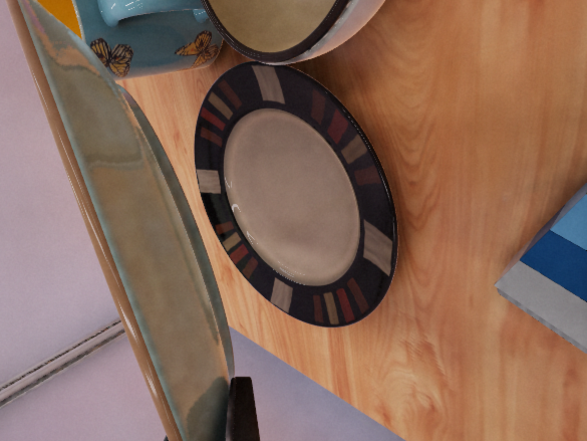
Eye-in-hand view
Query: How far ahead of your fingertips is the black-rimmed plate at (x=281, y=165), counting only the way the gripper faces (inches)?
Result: 8.2 inches
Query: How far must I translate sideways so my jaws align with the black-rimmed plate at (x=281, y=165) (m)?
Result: 0.025 metres right
